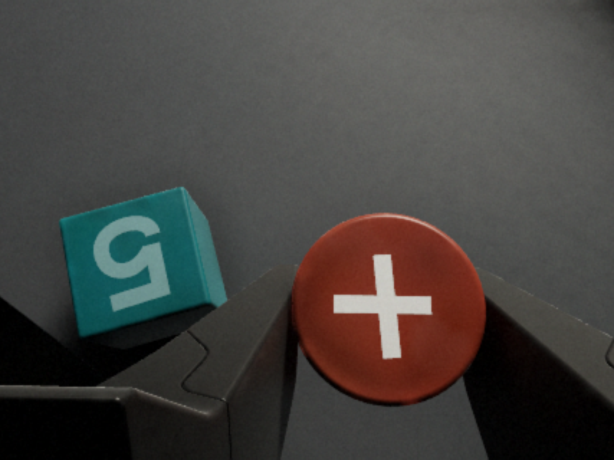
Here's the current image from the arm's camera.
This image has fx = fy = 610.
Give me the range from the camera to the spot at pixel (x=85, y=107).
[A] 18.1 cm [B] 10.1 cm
A
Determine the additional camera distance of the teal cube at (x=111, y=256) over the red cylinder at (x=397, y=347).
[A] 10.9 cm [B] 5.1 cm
B
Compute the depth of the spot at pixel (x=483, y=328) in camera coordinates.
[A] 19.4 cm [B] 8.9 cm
B
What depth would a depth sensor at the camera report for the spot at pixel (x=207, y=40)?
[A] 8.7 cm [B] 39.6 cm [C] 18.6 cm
C
